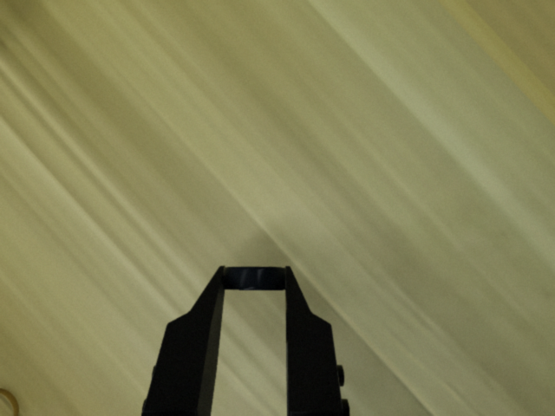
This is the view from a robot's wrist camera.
farther target (the surface at column 169, row 405, the black wide ring at column 257, row 277) - The black wide ring at column 257, row 277
the surface at column 179, row 412 distance from lens - 0.092 m
closest to lens, the surface at column 215, row 321 or the surface at column 336, row 394 - The surface at column 336, row 394
the surface at column 294, row 362 depth estimate - 0.103 m
